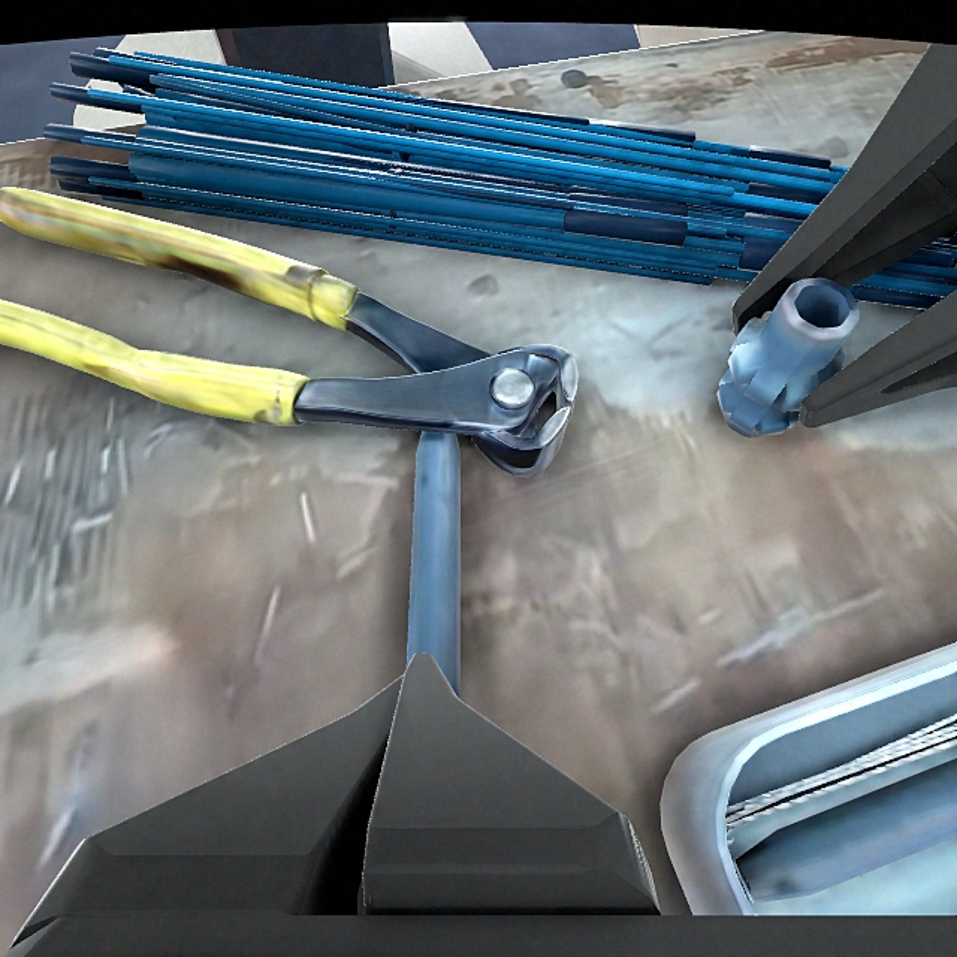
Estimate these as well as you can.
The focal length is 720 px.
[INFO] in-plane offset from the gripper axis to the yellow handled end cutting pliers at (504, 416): 0.6 inches right / 1.6 inches up
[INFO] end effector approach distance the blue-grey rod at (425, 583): 1.0 inches
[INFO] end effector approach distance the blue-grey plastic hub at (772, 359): 1.5 inches
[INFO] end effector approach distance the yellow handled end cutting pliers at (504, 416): 1.9 inches
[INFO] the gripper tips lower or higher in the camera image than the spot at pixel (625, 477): lower
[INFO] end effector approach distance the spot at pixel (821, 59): 6.1 inches
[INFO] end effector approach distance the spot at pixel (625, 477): 2.1 inches
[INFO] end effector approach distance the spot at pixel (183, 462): 2.2 inches
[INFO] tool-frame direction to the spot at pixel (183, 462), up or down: up
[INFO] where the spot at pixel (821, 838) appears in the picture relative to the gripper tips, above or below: below
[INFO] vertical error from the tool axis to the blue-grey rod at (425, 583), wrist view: 0.4 inches up
